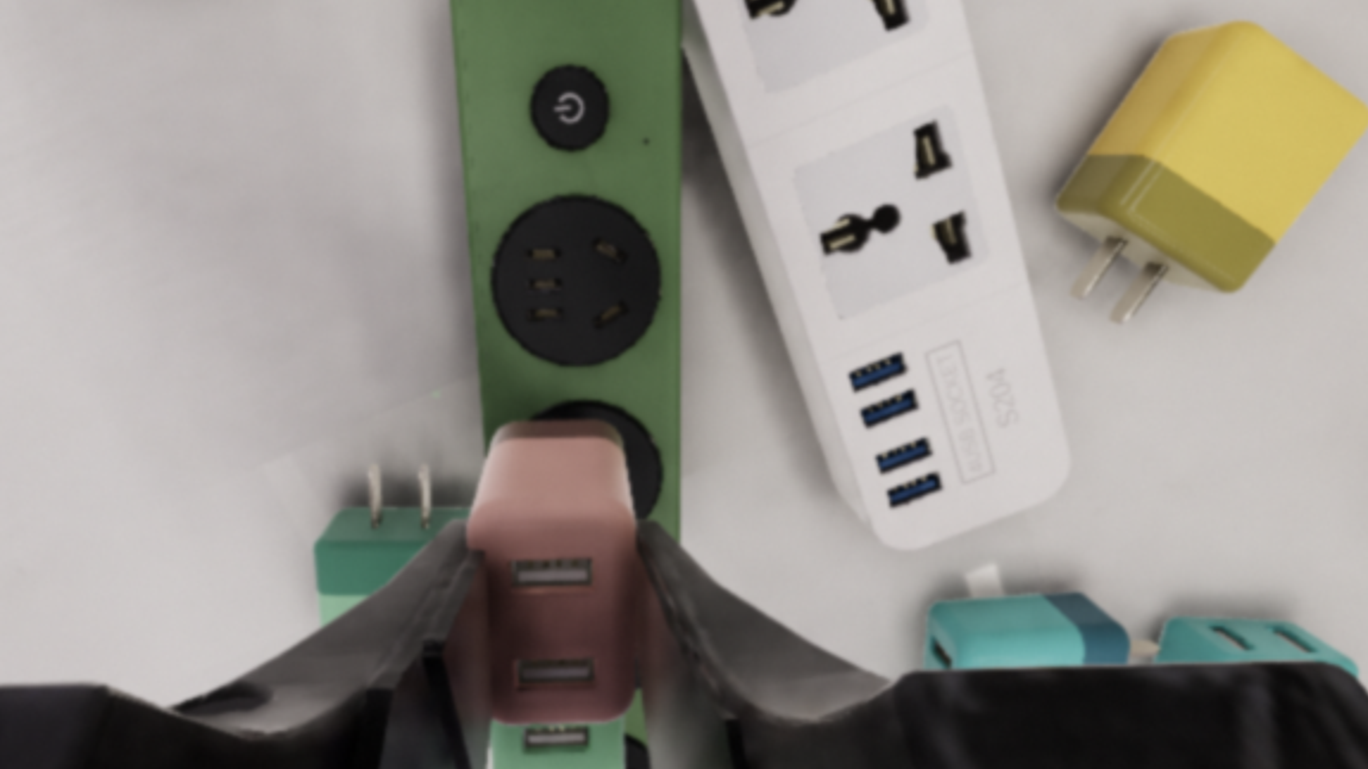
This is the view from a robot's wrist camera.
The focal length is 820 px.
width of the yellow plug at x=1226, y=94 in scene - 0.045 m
the pink plug at x=584, y=522 measured length - 0.056 m
object width the pink plug at x=584, y=522 - 0.023 m
foreground pick, the pink plug at x=584, y=522 vs the yellow plug at x=1226, y=94 - the pink plug
